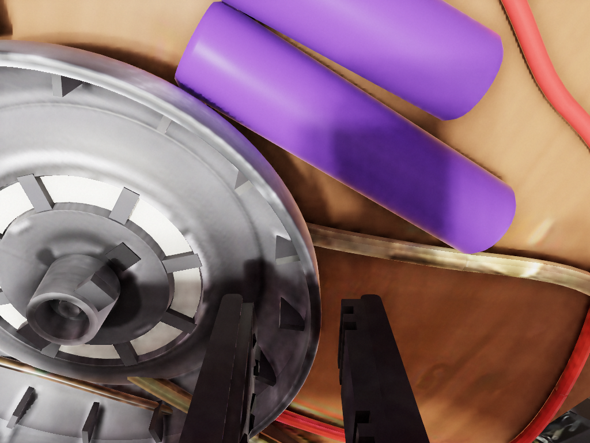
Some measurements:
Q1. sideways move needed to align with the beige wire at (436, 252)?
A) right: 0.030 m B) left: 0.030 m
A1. A

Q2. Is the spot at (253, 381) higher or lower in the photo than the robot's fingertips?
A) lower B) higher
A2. A

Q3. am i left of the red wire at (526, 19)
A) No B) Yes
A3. B

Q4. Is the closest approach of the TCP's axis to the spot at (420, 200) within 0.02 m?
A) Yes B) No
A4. B

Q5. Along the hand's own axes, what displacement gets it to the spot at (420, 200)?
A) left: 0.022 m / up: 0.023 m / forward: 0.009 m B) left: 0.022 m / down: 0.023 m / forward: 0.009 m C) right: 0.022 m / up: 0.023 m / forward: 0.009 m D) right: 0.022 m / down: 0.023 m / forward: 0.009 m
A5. C

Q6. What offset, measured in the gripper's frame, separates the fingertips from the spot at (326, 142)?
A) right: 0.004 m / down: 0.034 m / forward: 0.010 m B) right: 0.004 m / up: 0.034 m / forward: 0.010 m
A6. B

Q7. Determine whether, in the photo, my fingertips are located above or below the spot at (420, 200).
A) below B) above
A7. A

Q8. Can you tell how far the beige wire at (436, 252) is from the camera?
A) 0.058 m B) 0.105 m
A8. B

